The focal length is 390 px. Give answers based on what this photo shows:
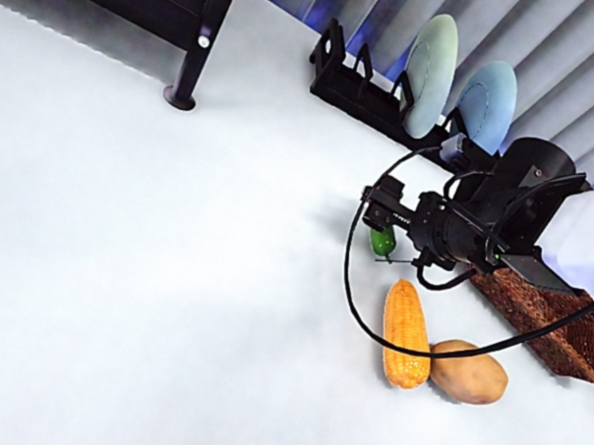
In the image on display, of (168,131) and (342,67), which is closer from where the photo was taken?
(168,131)

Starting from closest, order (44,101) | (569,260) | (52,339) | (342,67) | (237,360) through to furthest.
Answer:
(569,260) < (52,339) < (237,360) < (44,101) < (342,67)

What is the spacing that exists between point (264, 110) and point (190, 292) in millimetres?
298

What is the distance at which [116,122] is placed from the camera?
0.42 meters

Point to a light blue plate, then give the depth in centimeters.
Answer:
[490,97], 65.9 centimeters

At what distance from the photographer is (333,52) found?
0.60 metres

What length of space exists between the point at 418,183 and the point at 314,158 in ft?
0.72

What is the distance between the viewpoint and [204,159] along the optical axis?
1.466 feet

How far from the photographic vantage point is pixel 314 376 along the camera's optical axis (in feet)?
1.16

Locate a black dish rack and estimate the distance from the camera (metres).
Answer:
[357, 104], 0.655 metres

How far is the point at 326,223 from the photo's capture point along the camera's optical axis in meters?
0.49

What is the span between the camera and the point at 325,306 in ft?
1.34

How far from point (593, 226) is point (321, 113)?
0.48m

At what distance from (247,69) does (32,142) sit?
0.31 metres

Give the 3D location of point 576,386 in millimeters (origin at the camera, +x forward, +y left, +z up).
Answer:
(562, -457, -267)

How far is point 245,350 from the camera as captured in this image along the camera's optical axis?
1.110 feet

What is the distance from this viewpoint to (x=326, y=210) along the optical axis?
1.640 feet

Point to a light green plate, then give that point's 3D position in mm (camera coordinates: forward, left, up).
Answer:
(431,77), at (604, -210, 222)

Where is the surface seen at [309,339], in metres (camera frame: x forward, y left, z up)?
(0.375, -0.014, -0.114)

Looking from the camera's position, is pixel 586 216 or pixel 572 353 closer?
pixel 586 216
